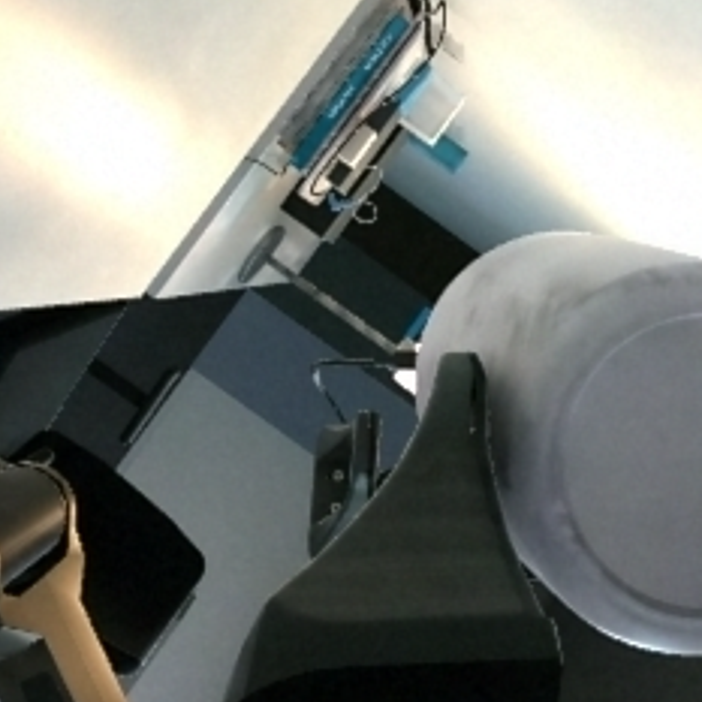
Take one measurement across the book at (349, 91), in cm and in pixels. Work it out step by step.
Physical size: about 26.6 cm
Edge pixels: (295, 165), (404, 18)
Apparent size = sqrt((404 - 295)^2 + (165 - 18)^2) = 183 px
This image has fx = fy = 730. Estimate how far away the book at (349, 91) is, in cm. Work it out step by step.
Depth = focal length * physical size / apparent size = 730 * 26.6 / 183 = 106.1 cm
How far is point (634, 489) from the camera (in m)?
0.101
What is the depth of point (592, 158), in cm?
134.9
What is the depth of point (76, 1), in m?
0.442
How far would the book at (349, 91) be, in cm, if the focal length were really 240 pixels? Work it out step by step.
Depth = focal length * physical size / apparent size = 240 * 26.6 / 183 = 34.9 cm
